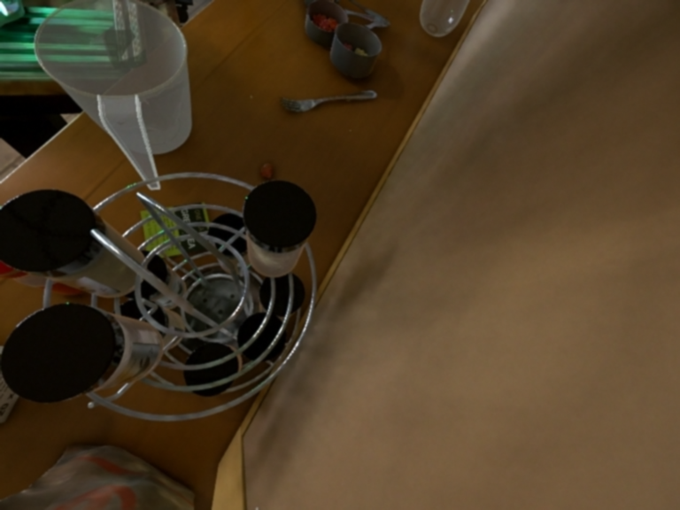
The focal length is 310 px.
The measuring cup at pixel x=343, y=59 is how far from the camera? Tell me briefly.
507 mm, roughly.
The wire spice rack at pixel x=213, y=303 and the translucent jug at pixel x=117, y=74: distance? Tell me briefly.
Straight line: 319 mm.
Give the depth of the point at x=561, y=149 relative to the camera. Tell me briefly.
104 mm, roughly.
